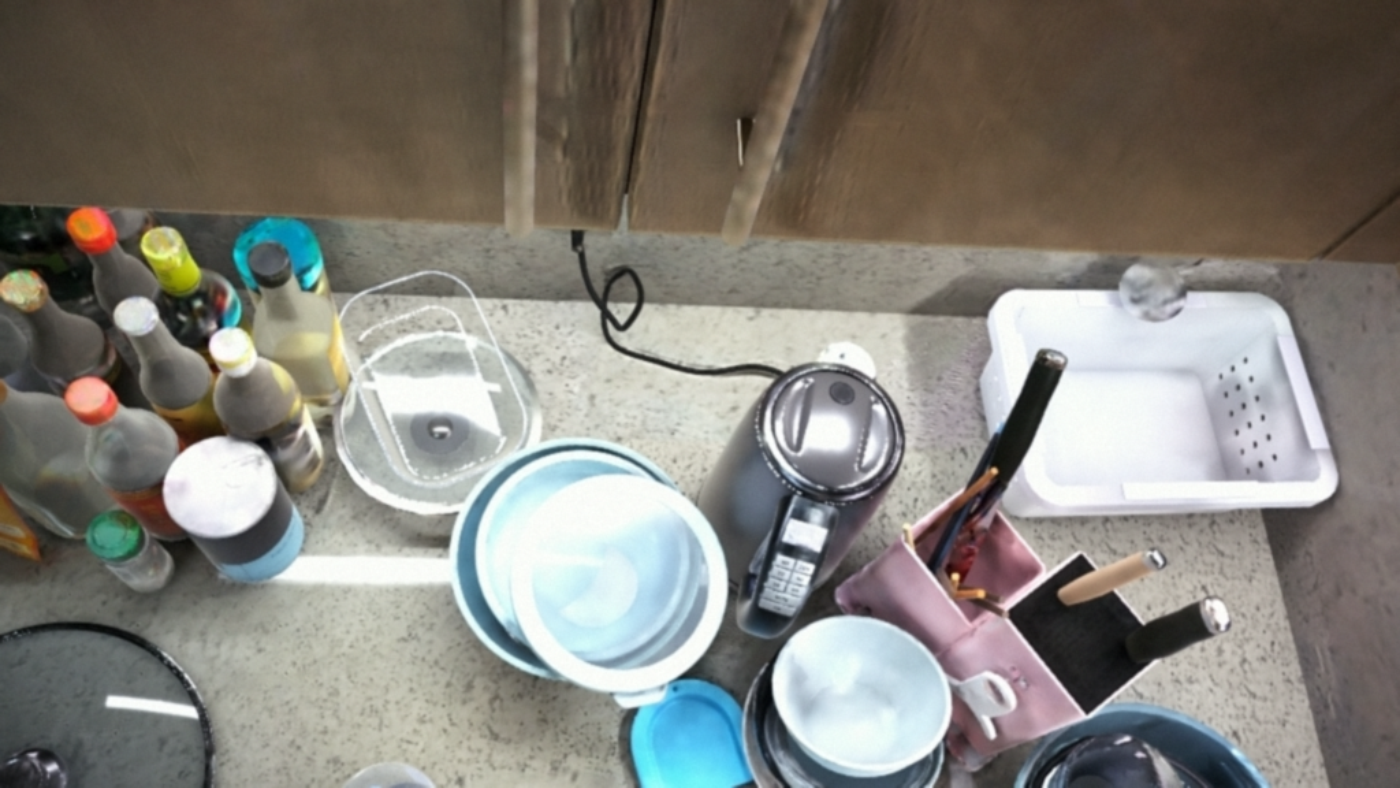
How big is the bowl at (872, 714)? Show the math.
True span: about 14.9 cm
Edges: (819, 620), (904, 767)
Apparent span = sqrt((904 - 819)^2 + (767 - 620)^2) = 170 px
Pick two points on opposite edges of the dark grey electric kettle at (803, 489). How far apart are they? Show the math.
True span: about 13.5 cm
Edges: (730, 438), (862, 530)
Apparent span = sqrt((862 - 730)^2 + (530 - 438)^2) = 161 px
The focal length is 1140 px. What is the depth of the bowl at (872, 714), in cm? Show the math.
Distance from the camera = focal length * true span / apparent span = 1140 * 14.9 / 170 = 99.9 cm
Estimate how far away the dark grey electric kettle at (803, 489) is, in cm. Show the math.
Distance from the camera = focal length * true span / apparent span = 1140 * 13.5 / 161 = 95.6 cm
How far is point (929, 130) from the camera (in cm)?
49.1
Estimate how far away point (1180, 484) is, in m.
1.068
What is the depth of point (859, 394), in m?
0.925
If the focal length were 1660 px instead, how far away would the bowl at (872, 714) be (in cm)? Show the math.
Distance from the camera = focal length * true span / apparent span = 1660 * 14.9 / 170 = 145.5 cm
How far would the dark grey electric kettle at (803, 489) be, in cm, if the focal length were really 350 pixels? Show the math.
Distance from the camera = focal length * true span / apparent span = 350 * 13.5 / 161 = 29.3 cm
